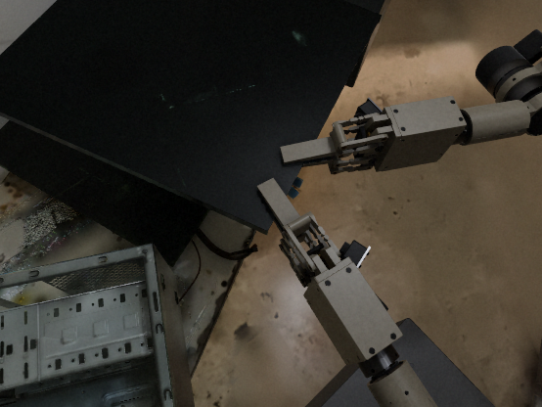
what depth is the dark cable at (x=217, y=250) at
693mm.
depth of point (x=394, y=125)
453mm.
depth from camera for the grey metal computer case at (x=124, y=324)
517mm.
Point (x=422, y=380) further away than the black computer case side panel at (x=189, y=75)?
Yes.
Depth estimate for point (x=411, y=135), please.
451mm.
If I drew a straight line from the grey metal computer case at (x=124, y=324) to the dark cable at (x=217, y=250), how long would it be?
209mm.
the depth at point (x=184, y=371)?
576mm.
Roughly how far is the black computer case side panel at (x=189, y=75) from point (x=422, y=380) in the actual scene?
1006mm.
